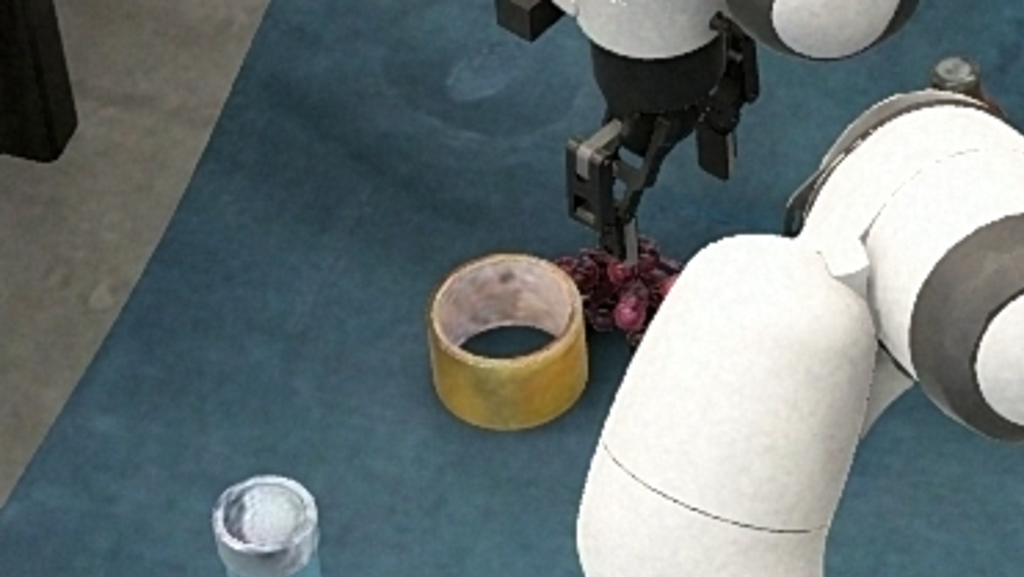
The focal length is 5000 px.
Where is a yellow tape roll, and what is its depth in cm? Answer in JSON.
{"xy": [495, 396], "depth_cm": 288.9}
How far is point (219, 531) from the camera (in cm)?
272.7
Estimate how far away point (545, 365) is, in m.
2.879
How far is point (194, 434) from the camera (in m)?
2.913
